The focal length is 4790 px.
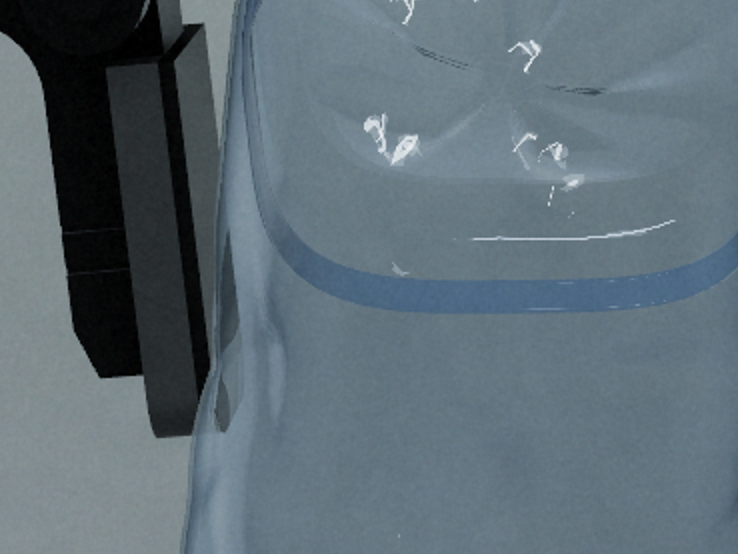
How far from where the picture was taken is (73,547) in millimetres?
650

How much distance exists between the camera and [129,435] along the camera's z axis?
666mm

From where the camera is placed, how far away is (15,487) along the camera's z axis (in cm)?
66.1

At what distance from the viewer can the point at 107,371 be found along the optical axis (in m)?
0.464

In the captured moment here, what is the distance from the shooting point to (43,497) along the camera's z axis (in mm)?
659

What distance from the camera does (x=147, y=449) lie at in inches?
26.11

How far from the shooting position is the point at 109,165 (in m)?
0.459

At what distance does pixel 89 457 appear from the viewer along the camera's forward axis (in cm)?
66.4

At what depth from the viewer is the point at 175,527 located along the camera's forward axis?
2.133 ft
